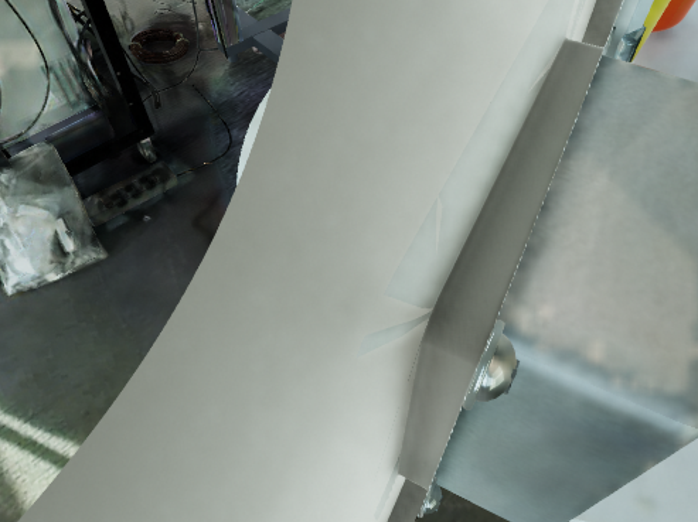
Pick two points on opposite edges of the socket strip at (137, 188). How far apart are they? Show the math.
Actual size ≈ 28.3 cm
Edge pixels: (88, 213), (172, 171)
Size in pixels = √((172 - 88)² + (213 - 171)²) = 94 px
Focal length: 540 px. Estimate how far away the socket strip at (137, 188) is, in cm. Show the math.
Depth = focal length · actual size / size in pixels = 540 · 28.3 / 94 = 162.6 cm
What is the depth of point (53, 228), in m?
1.56
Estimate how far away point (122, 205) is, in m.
1.69
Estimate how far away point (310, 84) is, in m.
0.02
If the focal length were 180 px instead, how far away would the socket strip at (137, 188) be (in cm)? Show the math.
Depth = focal length · actual size / size in pixels = 180 · 28.3 / 94 = 54.2 cm
